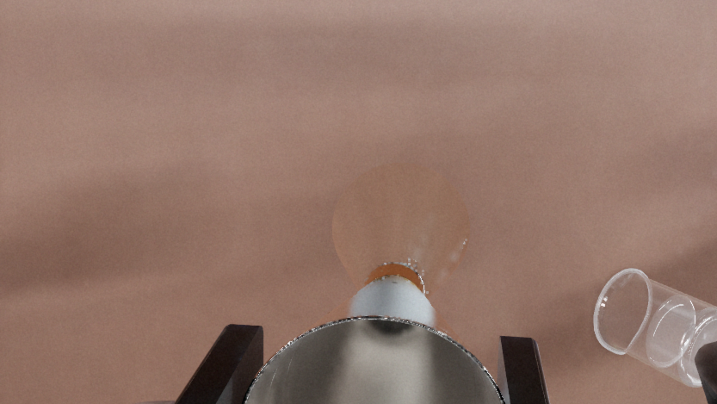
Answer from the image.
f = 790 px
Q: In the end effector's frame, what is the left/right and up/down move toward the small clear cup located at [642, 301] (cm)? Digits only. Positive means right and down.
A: (11.8, 9.2)
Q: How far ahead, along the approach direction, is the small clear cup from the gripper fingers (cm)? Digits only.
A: 25.8
